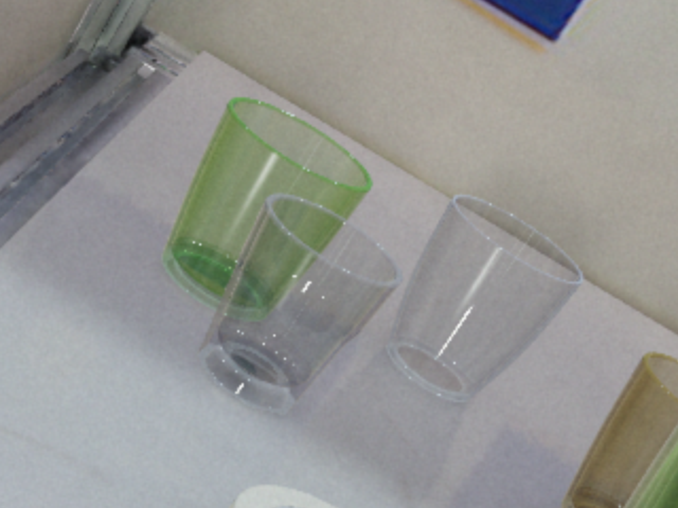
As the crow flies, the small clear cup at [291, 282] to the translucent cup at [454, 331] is 15.1 centimetres.
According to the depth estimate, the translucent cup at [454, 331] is 72.3 centimetres from the camera.
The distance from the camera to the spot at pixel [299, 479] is 58.7 centimetres.
